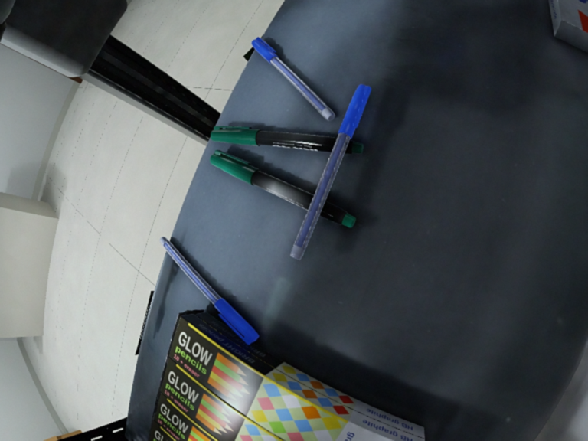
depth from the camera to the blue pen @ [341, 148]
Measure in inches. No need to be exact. 7 in
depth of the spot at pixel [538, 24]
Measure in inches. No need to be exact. 6 in
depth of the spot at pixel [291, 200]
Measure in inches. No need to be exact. 8 in
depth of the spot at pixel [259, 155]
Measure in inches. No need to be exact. 9 in
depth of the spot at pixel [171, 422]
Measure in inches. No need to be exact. 8 in
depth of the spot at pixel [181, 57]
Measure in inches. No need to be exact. 68 in
